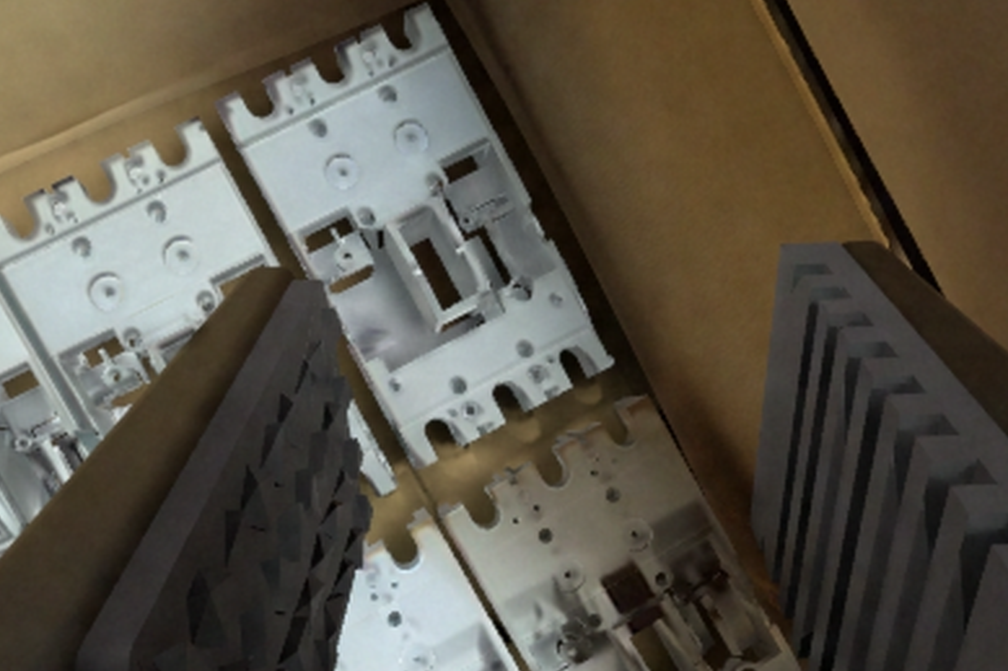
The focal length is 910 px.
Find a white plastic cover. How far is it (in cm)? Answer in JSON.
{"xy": [159, 294], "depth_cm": 27.9}
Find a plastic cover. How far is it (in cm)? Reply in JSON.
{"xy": [633, 509], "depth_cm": 28.4}
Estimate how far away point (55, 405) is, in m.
0.275
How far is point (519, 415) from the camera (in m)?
0.324
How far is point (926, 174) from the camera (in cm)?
14.9
